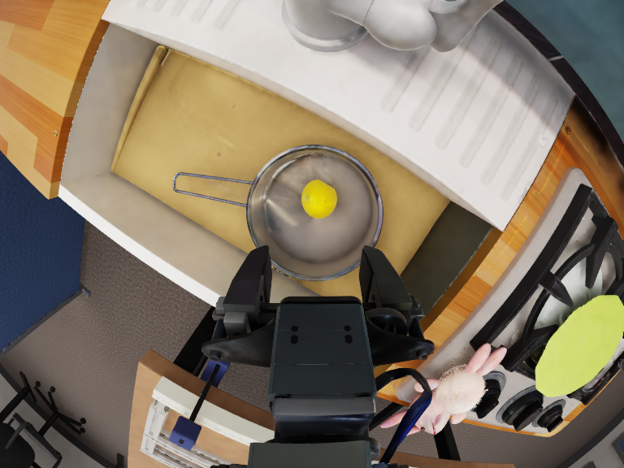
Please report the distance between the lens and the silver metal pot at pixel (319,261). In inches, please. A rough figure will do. Roughly 10 inches.
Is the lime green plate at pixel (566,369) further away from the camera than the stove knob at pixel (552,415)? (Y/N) N
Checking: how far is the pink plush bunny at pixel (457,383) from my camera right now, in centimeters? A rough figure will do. Somewhere near 15 centimeters.
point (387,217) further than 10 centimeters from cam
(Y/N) Y
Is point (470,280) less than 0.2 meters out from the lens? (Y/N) Y
